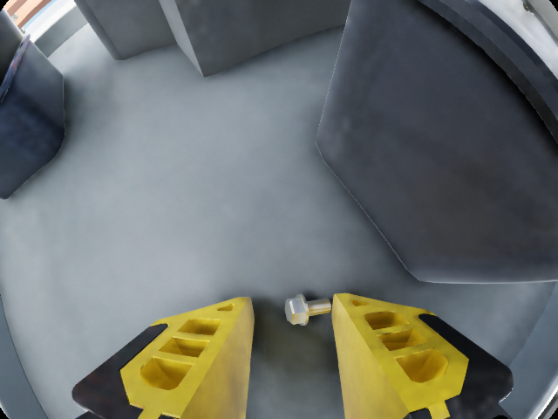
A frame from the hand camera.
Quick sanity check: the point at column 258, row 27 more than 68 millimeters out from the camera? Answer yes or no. Yes.
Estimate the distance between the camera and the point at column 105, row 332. Approx. 89 millimeters.
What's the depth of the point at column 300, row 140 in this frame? Approx. 111 millimeters.
